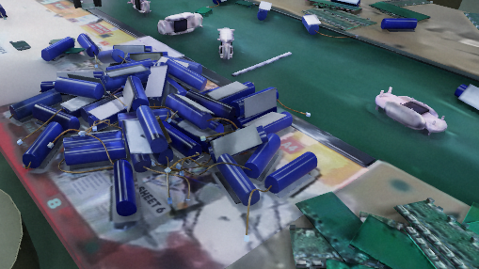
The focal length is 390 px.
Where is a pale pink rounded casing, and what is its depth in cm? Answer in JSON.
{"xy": [409, 117], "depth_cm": 48.9}
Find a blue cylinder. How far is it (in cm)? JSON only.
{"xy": [264, 160], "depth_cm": 41.0}
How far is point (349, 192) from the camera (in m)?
0.399
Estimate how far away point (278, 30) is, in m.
0.770
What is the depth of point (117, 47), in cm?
63.3
